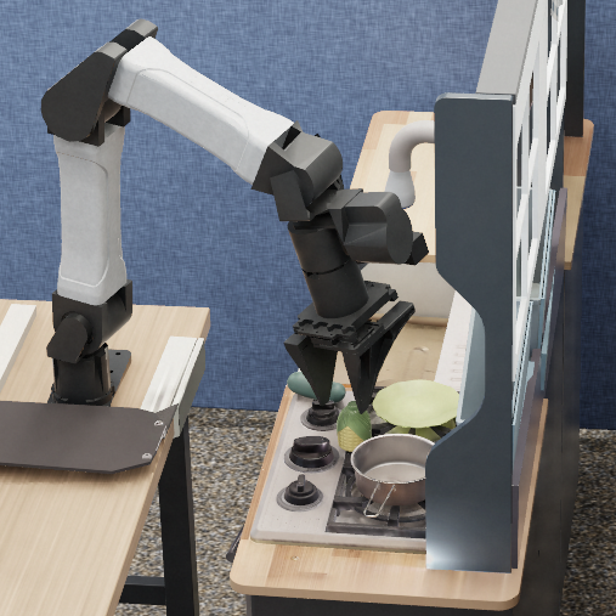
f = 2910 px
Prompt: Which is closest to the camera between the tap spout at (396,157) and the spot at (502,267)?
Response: the spot at (502,267)

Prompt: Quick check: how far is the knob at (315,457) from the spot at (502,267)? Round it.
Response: ~42 cm

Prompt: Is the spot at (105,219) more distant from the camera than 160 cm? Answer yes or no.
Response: yes

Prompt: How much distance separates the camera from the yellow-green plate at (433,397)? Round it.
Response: ~314 cm

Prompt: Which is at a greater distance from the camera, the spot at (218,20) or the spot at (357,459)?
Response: the spot at (218,20)

